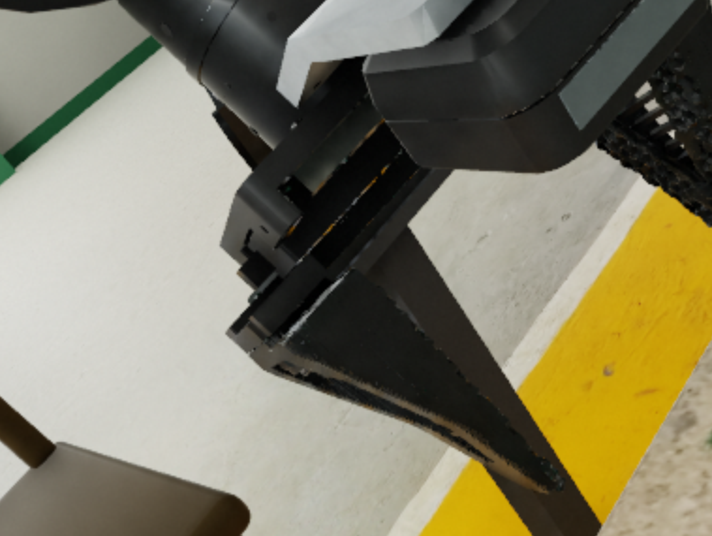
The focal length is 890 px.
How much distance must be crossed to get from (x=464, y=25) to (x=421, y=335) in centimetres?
7.5

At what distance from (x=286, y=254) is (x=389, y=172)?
4.7 centimetres

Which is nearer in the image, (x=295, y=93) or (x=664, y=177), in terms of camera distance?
(x=295, y=93)

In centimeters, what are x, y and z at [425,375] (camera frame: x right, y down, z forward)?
(1.5, 2.3, 18.8)

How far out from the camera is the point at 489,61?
12.6 cm

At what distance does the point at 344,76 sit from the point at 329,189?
0.03 metres

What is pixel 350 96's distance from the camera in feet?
0.61

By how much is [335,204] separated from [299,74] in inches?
1.55

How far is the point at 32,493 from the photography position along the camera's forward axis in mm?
761

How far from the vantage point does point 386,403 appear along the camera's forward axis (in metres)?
0.22

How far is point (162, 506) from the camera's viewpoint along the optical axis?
0.62 m

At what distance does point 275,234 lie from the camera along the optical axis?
18.4 cm

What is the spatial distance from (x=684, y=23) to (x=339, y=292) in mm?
77

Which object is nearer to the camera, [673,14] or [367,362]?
[673,14]

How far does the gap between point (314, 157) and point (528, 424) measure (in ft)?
1.98

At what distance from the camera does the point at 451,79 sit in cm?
13.3

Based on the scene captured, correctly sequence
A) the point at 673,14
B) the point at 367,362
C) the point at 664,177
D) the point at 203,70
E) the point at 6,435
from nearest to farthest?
the point at 673,14, the point at 367,362, the point at 203,70, the point at 664,177, the point at 6,435

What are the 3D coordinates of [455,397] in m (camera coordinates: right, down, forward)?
(0.021, 0.028, 0.192)

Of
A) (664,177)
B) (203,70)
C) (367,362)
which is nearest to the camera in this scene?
(367,362)

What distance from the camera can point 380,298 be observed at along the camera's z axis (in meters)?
0.18

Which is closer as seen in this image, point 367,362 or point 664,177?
point 367,362

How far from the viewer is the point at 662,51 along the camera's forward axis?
5.37 inches

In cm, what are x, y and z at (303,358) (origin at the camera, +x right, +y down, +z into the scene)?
(-1.1, 1.8, 17.8)
